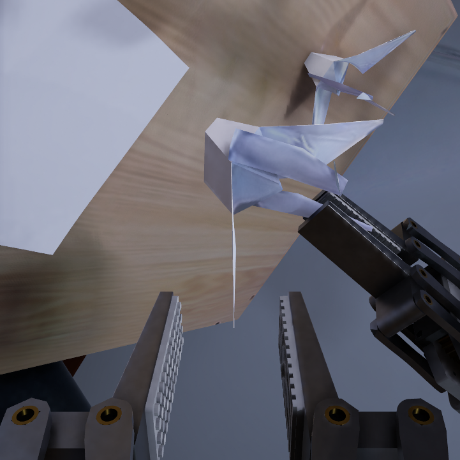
The gripper needs to line up with the origami crane at (276,151); what side-to-side move does that take? Reply in plain English. -> It's 21 mm to the right.
How far are the tips of the gripper jaws from pixel (270,9)? Reply in plain English. -> 337 mm in a straight line.
Relative to the hand, does pixel (31,336) fall on the left or right? Reply in plain English. -> left
